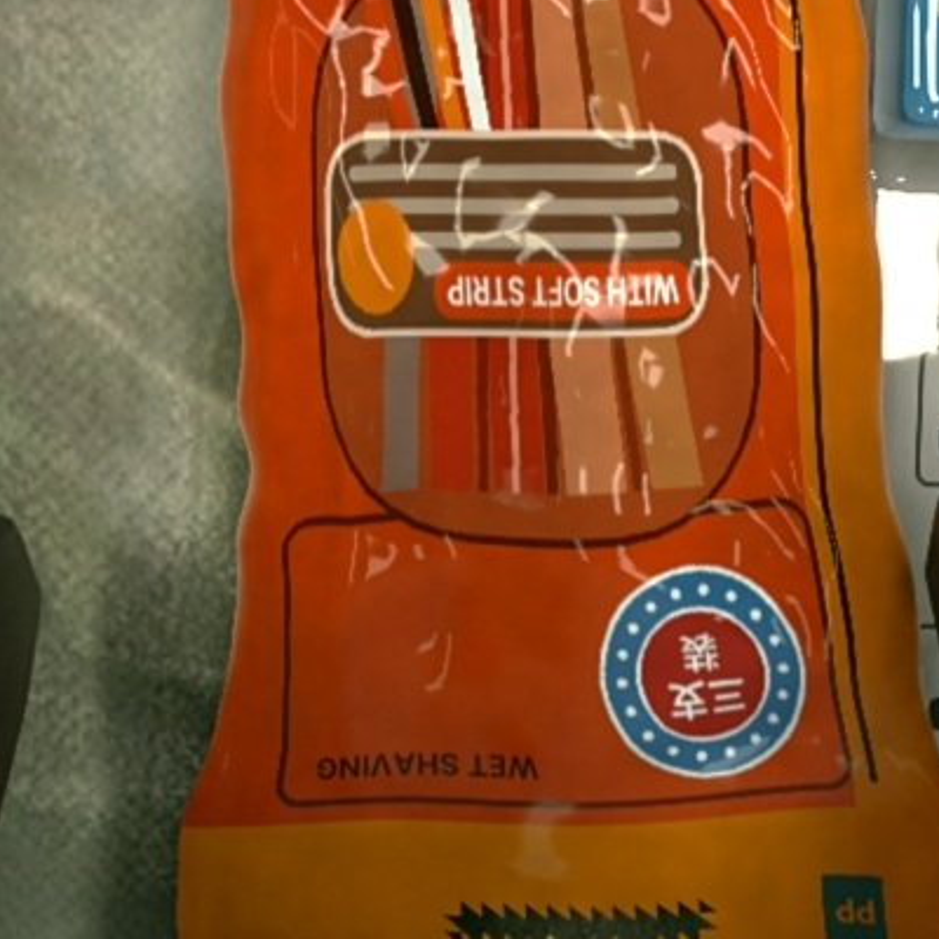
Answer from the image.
the spot at [296, 449] approach depth from the gripper tips: 6 millimetres.
the spot at [834, 315] sideways correction: 33 millimetres to the right.
left or right from the jaws to the spot at [296, 449]: Left.
the spot at [834, 315] along-axis distance ahead of gripper: 10 millimetres.
